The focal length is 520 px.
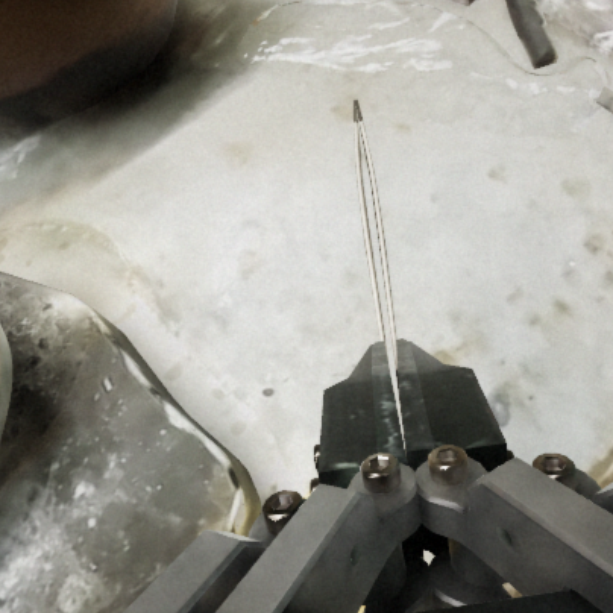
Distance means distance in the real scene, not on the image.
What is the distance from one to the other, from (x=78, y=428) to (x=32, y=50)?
157mm

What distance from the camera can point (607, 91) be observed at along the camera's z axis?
238mm

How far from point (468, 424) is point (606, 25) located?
0.842 feet

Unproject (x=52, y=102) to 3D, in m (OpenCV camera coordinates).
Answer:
(-0.122, -0.100, 0.273)

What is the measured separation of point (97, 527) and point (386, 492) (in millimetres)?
132

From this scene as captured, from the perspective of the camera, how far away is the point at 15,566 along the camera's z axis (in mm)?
168

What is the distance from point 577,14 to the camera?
0.25m

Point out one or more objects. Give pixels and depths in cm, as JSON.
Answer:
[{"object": "clear plastic sheet", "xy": [484, 91], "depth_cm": 24.5}, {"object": "steel tweezers", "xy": [389, 290], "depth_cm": 14.0}]

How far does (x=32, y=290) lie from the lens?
213 mm

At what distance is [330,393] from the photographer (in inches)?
3.96

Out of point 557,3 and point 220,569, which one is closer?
point 220,569

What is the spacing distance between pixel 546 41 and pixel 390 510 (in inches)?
10.83

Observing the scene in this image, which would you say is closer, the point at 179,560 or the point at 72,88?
the point at 179,560

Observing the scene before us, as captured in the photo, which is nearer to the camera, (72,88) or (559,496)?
(559,496)

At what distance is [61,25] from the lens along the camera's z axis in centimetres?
22.6

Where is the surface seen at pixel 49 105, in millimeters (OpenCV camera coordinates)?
(-124, -100, 275)

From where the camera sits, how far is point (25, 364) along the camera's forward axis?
199 millimetres

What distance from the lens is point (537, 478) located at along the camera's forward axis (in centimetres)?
5.3
